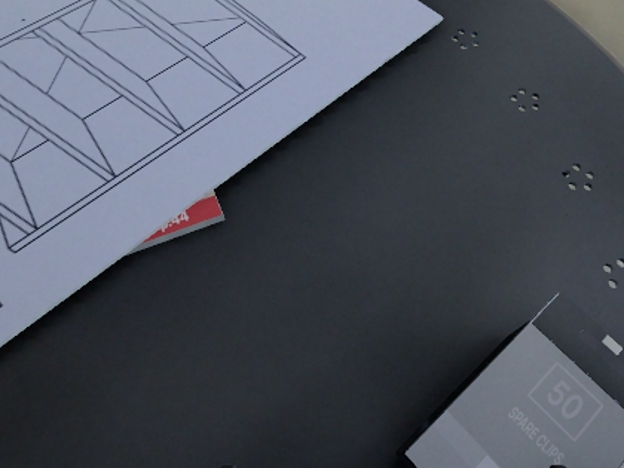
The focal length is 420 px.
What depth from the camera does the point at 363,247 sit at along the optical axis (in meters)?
0.190

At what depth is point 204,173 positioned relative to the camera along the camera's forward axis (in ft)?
0.675

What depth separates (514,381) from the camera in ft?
0.445

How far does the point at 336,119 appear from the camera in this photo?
0.742 ft

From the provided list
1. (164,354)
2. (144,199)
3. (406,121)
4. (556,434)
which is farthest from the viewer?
(406,121)

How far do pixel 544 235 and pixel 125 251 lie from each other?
18.7 centimetres

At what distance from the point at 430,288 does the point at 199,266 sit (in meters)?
0.101

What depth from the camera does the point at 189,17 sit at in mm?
257

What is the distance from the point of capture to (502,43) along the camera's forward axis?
247mm

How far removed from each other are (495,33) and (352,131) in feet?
0.377

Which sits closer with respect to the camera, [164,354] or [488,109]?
[164,354]

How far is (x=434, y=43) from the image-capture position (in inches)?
9.82

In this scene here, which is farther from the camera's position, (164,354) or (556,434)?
(164,354)

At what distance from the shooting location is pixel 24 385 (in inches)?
6.78

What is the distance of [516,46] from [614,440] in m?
0.218

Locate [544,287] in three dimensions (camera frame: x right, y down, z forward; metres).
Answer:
(0.104, 0.024, 0.174)

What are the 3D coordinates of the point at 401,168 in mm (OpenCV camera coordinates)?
(46, -32, 209)
